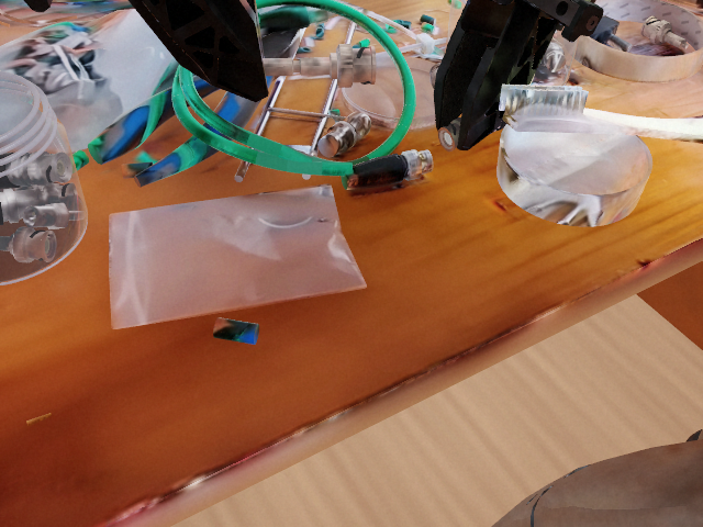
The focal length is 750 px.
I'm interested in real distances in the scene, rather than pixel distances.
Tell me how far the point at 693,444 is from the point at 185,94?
30.6 centimetres

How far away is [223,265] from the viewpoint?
1.034ft

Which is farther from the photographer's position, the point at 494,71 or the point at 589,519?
the point at 589,519

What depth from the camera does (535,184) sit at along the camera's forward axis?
1.096 feet

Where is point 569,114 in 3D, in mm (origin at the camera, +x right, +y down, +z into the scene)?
(102, -69, 351)

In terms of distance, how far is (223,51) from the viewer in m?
0.236

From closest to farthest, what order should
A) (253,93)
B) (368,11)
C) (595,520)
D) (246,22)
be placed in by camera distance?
1. (246,22)
2. (253,93)
3. (595,520)
4. (368,11)

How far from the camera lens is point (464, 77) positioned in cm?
37.3

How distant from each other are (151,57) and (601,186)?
23.6 cm

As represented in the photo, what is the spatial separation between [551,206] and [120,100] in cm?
22.0

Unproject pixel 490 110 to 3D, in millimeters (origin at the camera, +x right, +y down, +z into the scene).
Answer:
(66, -73, 359)

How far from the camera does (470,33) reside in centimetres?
35.8

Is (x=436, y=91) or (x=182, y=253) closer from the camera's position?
(x=182, y=253)

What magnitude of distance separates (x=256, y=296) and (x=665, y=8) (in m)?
0.342

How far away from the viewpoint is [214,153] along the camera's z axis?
14.41 inches

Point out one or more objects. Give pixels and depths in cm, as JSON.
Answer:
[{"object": "white handled brush", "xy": [553, 118], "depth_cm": 34.5}, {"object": "clear zip bag", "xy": [265, 231], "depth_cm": 33.1}, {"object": "blue handled pliers", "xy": [126, 134], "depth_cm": 36.3}, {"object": "silver bnc double connector", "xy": [360, 64], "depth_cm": 25.9}]

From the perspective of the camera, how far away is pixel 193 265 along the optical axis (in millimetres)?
315

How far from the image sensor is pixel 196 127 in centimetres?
35.6
